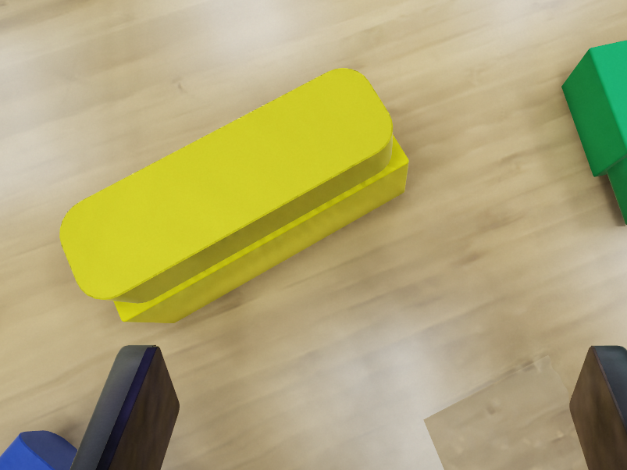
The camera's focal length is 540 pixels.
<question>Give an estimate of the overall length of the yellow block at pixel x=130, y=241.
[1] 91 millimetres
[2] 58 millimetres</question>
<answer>[1]</answer>
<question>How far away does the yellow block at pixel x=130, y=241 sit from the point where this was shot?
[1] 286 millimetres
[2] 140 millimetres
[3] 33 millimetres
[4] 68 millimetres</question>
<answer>[2]</answer>
